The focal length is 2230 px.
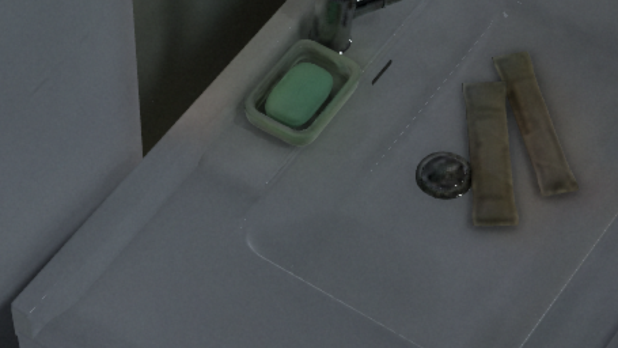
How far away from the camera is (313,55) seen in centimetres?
247.0

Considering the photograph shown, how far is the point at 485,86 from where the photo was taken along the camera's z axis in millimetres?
2630

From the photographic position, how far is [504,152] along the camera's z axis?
2570 millimetres

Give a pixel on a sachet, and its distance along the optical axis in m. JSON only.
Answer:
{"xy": [541, 152], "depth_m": 2.570}

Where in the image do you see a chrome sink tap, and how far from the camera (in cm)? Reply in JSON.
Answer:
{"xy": [332, 4], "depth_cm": 241.1}

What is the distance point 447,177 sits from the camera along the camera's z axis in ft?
8.359

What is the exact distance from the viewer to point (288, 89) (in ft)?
7.942

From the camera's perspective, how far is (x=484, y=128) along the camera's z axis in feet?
8.497

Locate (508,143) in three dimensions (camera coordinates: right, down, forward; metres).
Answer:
(0.231, -0.035, 2.582)

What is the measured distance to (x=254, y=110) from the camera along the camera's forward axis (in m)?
2.408

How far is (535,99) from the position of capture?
103.03 inches

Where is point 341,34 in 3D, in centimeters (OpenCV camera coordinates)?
(3.6, -15.4, 245.7)

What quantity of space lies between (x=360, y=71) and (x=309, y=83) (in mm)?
61
